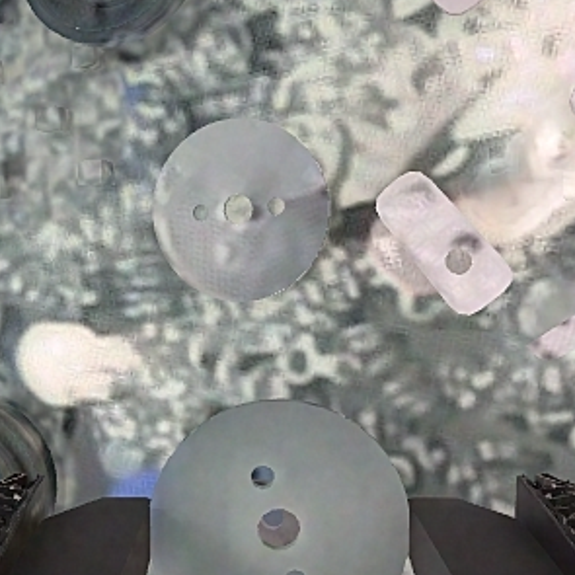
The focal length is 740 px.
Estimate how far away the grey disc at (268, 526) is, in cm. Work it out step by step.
True size ≈ 4.3 cm
Endpoints: (150, 526), (408, 526)
Apparent size = 408 - 150 = 258 px
Depth = focal length × true size / apparent size = 740 × 4.3 / 258 = 12.3 cm
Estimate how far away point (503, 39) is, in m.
0.16
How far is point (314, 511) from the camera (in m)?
0.12
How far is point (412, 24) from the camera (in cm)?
17.0
